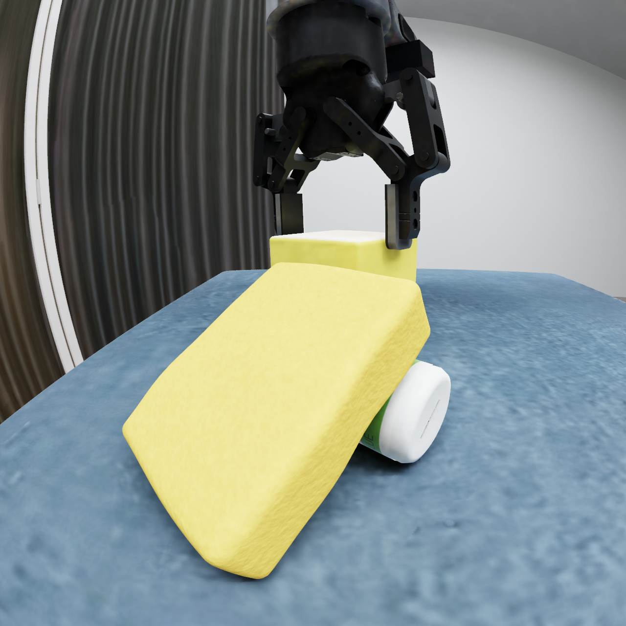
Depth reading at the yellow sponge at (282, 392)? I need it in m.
0.078 m.
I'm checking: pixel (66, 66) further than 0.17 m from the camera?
Yes.
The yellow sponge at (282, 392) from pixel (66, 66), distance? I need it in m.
0.696 m.
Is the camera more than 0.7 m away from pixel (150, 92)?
No.
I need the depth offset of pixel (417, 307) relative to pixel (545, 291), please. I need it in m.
-0.257 m.
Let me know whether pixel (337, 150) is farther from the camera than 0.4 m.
No.
